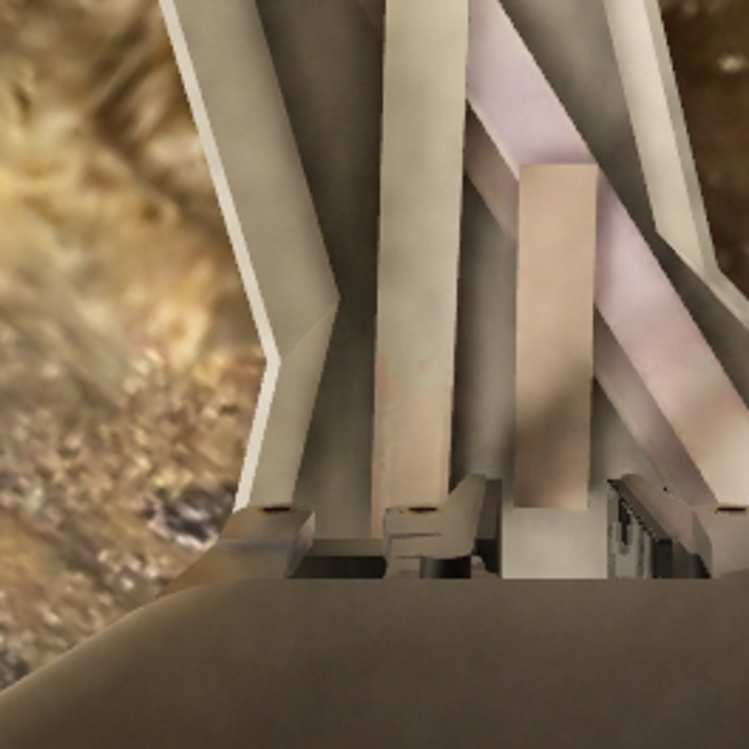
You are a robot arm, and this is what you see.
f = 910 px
Query: At what distance from the camera does the long strip at [424, 63] appear? Answer in centimetres. Reply in plain English.
Result: Approximately 17.6 cm.
Query: What's your best estimate of how long the offcut at [557, 236] is? Answer in centimetres. Reply in plain English.
Result: Best guess, 7.3 cm.
Query: What gripper opening do I need for the offcut at [557, 236]? Answer in centimetres. Reply in plain English.
Result: That'd be about 1.5 cm.
Query: What's the distance to the offcut at [557, 236] from the camera position? Answer in centimetres. Reply in plain English.
Result: The camera is 18.0 cm from the offcut at [557, 236].
